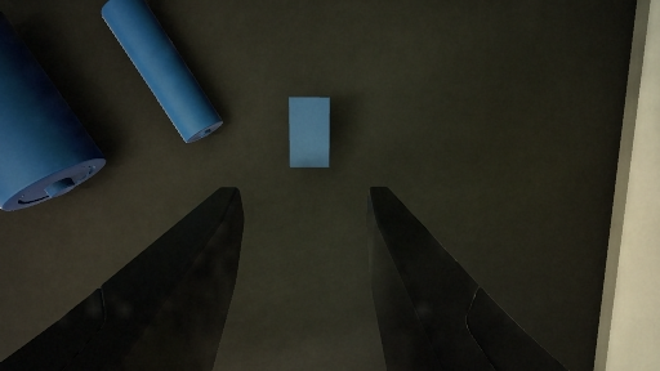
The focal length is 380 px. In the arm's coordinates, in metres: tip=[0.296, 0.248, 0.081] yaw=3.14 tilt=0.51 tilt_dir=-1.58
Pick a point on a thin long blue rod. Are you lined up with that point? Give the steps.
Thin long blue rod: pixel (199, 116)
Spot straight below the gripper: (314, 176)
Offset right in the picture ≈ -0.038 m
Offset up in the picture ≈ 0.022 m
Picture right, in the arm's axes = (cos(yaw), sin(yaw)) = (cos(3.14), sin(3.14)) = (-1.000, 0.002)
Picture up, in the arm's axes = (-sin(yaw), cos(yaw)) = (-0.002, -1.000)
Move = offset right × picture right + offset up × picture up = -0.038 × (-1.000, 0.002) + 0.022 × (-0.002, -1.000) = (0.038, -0.022) m
Target = tip + move = (0.296, 0.248) + (0.038, -0.022) = (0.334, 0.226) m
Distance to move = √(0.038² + (-0.022)²) = 0.044 m
Lined up (within 0.02 m)? 0.044 ≥ 0.02, so no
